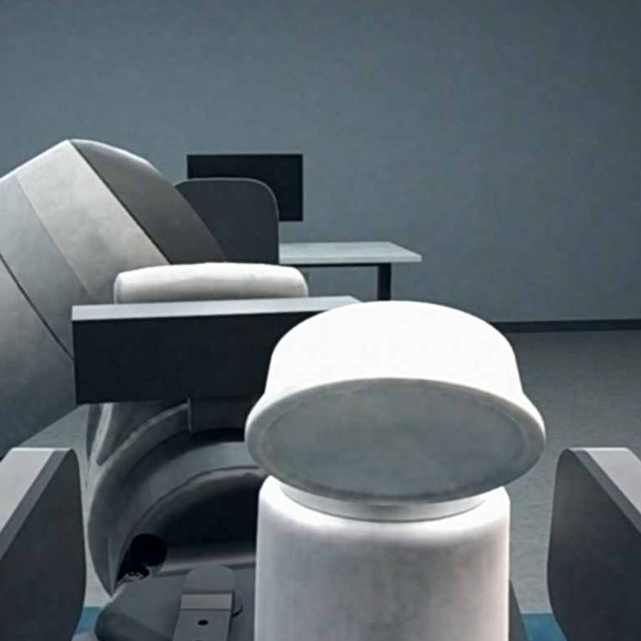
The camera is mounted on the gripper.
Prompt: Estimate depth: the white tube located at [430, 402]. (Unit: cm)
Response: Close to 8.4 cm.

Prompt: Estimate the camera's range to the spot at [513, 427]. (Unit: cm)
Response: Roughly 8.8 cm.

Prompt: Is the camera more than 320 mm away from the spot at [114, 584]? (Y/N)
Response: N

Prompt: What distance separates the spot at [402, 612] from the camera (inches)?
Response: The depth is 4.4 in.

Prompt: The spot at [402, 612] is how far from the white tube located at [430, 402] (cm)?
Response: They're about 4.0 cm apart.

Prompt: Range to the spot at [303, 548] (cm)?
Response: That's 11.2 cm.

